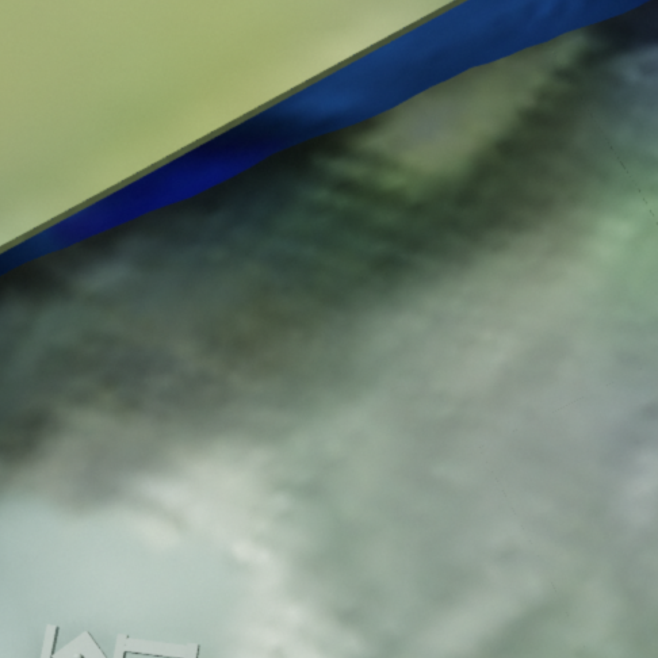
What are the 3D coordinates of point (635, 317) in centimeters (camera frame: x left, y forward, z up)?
(-3.6, 17.1, 0.1)

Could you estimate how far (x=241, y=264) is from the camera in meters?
0.172

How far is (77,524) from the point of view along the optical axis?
6.47 inches

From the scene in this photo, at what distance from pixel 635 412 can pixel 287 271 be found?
43 mm

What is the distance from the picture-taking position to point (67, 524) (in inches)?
6.46

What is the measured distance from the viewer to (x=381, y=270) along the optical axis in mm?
173

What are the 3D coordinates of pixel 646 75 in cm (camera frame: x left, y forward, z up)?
(-3.9, 18.1, 3.1)

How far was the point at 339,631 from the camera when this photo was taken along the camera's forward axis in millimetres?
160

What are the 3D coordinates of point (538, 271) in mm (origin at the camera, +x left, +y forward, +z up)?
(-25, 173, 7)

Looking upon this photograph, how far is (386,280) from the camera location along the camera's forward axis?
0.172m

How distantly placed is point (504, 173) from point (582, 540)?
45mm

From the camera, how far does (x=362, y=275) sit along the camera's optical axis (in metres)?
0.173

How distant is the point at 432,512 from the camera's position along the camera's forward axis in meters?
0.163

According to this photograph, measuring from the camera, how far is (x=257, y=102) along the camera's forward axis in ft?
0.482

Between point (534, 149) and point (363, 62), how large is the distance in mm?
24

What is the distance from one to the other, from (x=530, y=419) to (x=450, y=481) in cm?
1.2
